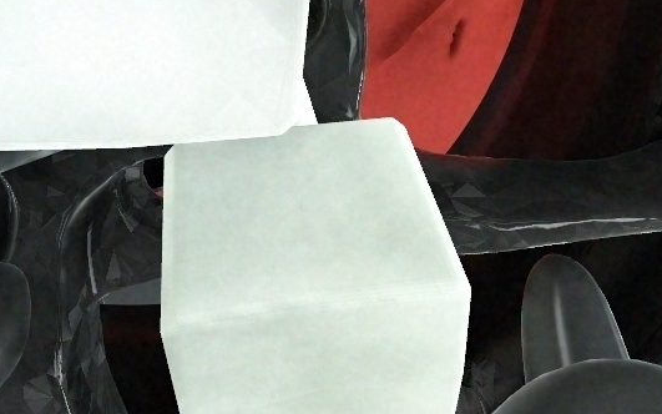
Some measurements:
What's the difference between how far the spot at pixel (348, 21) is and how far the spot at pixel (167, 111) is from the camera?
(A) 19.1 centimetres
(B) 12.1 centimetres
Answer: B
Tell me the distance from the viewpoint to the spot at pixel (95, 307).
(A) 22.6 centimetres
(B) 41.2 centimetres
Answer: A
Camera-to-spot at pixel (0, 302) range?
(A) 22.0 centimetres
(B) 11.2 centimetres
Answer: B
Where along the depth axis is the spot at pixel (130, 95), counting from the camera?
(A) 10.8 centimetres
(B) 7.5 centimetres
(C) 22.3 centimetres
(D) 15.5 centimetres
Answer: B
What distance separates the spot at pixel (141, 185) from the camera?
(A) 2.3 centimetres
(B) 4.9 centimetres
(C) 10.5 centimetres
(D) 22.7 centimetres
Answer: D
